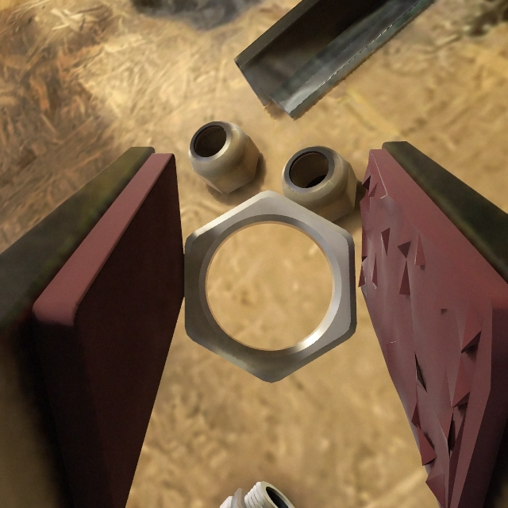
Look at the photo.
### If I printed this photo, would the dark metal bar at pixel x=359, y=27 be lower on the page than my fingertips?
no

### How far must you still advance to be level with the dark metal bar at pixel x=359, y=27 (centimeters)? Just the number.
20.8

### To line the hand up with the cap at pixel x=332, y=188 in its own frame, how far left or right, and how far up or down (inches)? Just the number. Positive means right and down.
[1.1, 1.4]

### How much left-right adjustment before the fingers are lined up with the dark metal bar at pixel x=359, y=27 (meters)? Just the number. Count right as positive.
0.046

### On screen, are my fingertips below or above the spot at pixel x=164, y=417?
above

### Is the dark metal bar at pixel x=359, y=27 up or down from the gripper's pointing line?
up

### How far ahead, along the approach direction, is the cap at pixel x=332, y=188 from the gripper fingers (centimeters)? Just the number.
13.1

